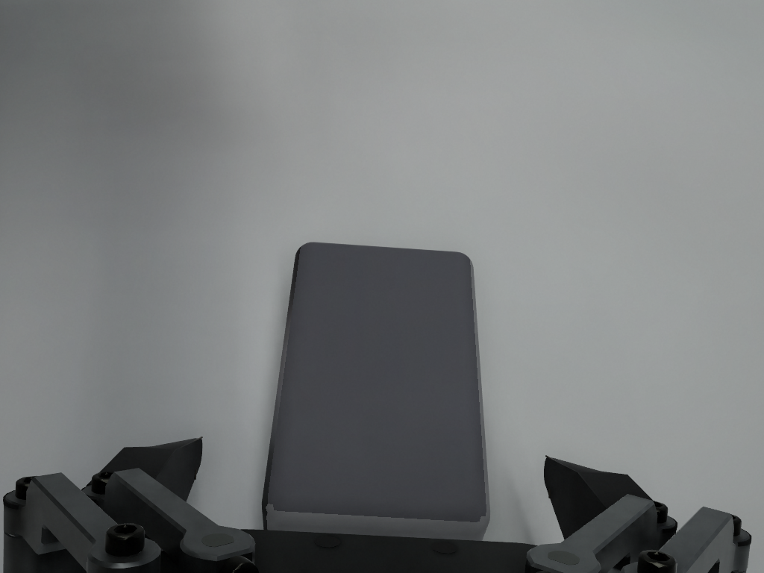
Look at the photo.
What's the planar correction from the current tool axis to point (298, 115)? Answer: left 3.2 cm, then up 10.9 cm
you're the gripper. is point (116, 308) less than 20 cm from your fingertips? Answer: yes
Give the horizontal offset in the image from the fingertips to point (154, 362). Answer: left 7.3 cm
